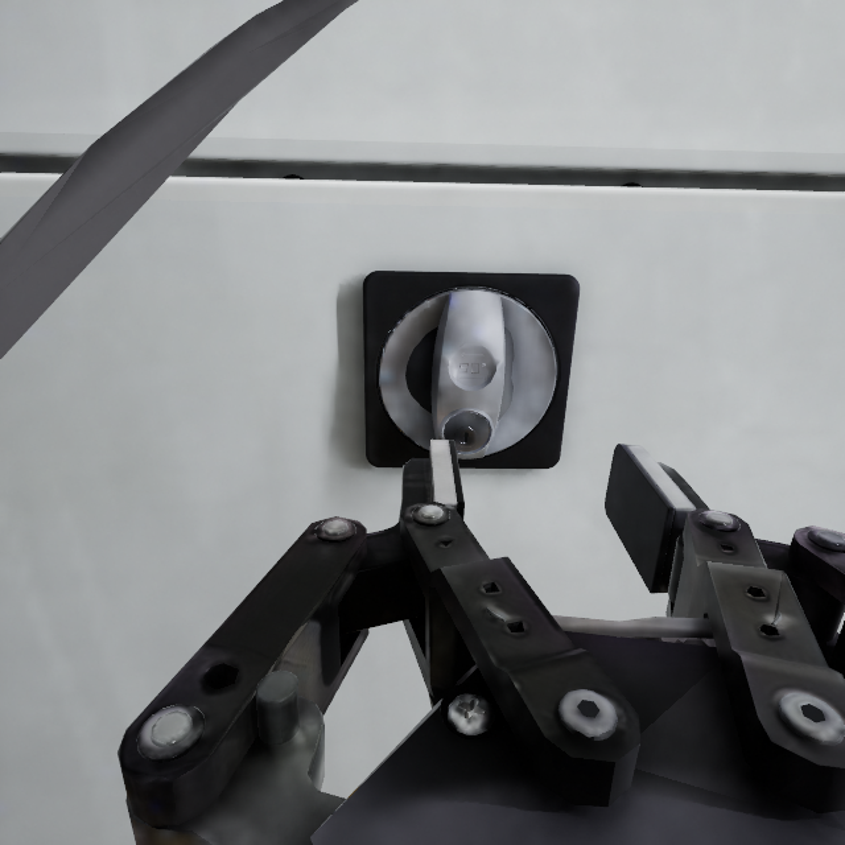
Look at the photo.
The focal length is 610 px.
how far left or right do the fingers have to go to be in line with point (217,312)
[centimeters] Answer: 11.2 cm left
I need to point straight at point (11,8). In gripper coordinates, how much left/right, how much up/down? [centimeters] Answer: 18.2 cm left, then 13.4 cm up
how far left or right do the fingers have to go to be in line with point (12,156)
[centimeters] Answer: 20.2 cm left
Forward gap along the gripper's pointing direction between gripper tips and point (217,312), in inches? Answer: 3.7 in
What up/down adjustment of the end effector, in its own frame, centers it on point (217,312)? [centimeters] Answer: 2.5 cm up
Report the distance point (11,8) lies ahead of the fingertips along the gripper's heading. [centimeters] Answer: 11.8 cm
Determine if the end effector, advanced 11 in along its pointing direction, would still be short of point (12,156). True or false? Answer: false
